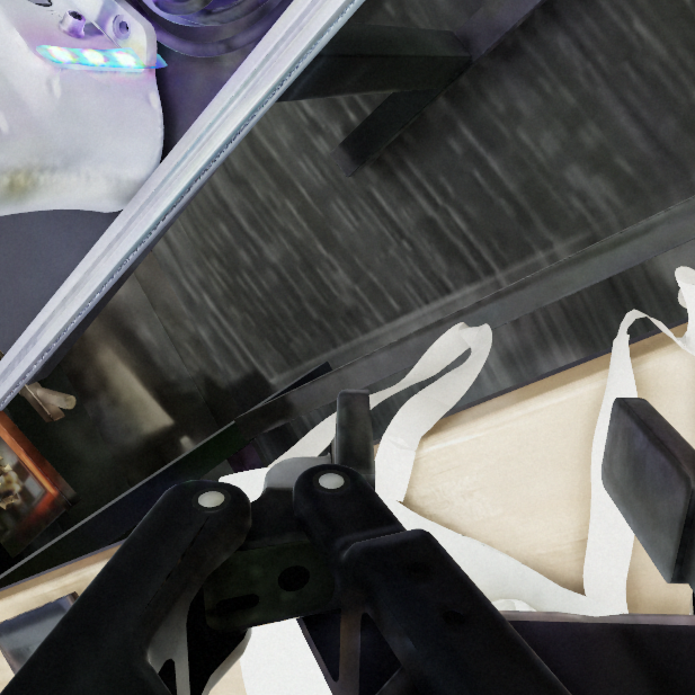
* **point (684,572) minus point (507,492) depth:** -28.0 cm
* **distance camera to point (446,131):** 140.2 cm
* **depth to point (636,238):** 97.1 cm
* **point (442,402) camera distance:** 45.1 cm
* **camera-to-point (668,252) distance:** 128.3 cm
